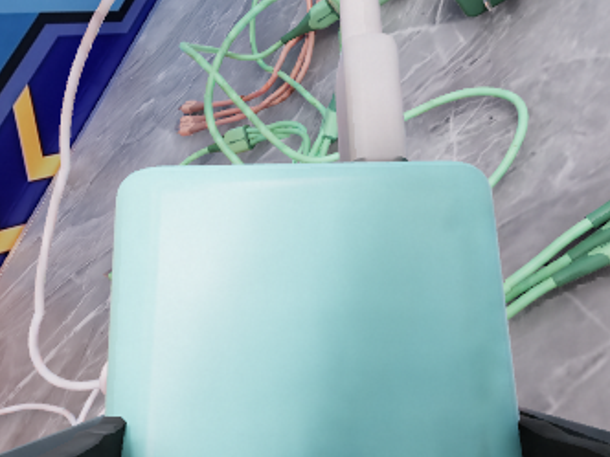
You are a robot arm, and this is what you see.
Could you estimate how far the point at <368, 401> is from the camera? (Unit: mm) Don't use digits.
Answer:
sixty-two millimetres
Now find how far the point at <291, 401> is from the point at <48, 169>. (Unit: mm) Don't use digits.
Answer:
six hundred twenty-four millimetres
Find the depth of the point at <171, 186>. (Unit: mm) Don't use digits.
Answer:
sixty-seven millimetres
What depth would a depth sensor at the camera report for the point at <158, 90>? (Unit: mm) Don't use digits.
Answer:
five hundred forty-two millimetres
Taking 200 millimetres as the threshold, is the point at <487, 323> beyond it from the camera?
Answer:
no
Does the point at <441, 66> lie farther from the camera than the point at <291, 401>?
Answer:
yes
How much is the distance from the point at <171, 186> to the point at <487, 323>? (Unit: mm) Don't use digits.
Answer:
thirty-four millimetres
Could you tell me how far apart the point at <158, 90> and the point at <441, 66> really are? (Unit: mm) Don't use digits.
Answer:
two hundred eighty-three millimetres
